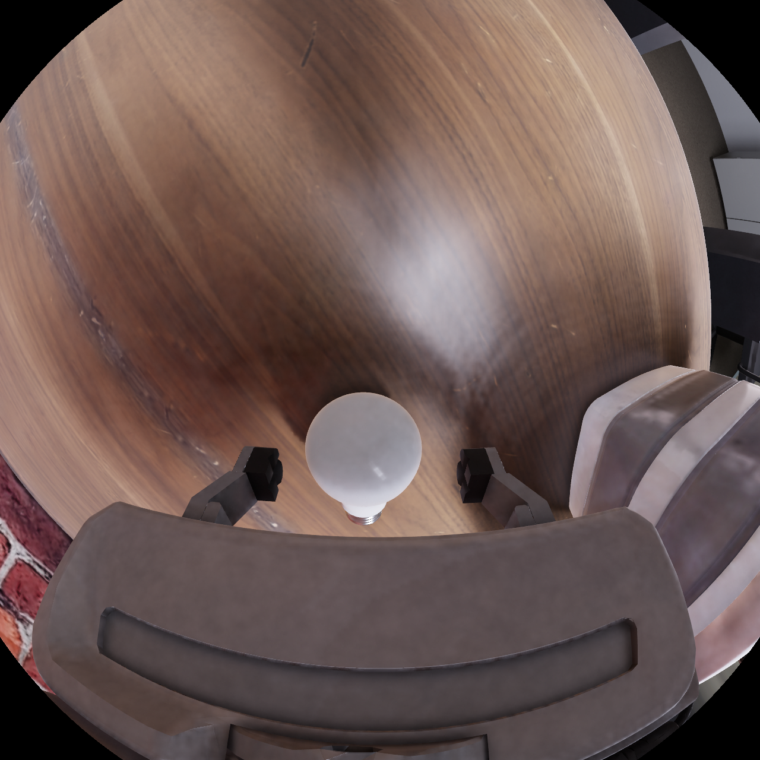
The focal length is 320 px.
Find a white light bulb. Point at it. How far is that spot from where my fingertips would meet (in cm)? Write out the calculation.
Where the fingertips would meet: at (368, 458), depth ≈ 13.2 cm
White light bulb: at (364, 474), depth ≈ 13.1 cm
Forward = object depth - fingertip depth = 13.1 - 13.2 = -0.1 cm
Right of the fingertips ≈ -0.2 cm
Down from the fingertips ≈ 0.7 cm
Distance = √(forward² + right² + down²) = √((-0.1)² + (-0.2)² + 0.7²) = 0.7 cm
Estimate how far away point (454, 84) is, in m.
0.116
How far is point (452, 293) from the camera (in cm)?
16.5
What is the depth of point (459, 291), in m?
0.165
